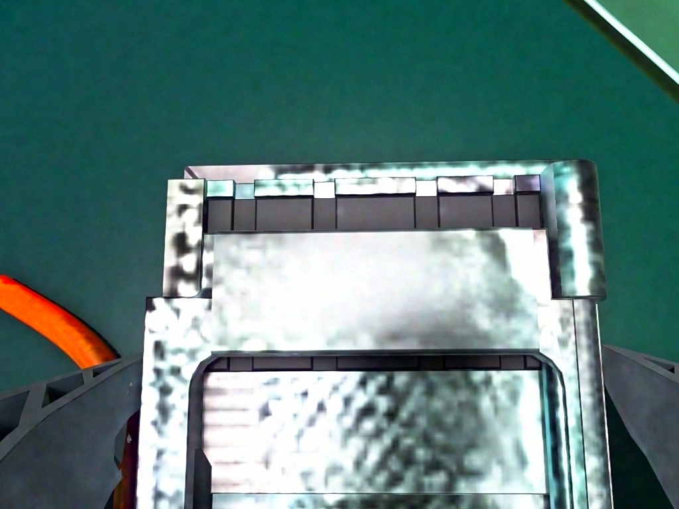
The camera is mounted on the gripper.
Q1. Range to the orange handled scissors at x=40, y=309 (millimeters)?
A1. Looks like 152 millimetres.

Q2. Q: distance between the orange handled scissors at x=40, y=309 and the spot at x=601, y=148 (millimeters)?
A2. Approximately 132 millimetres.

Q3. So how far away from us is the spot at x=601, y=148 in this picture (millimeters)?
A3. Roughly 160 millimetres from the viewpoint.

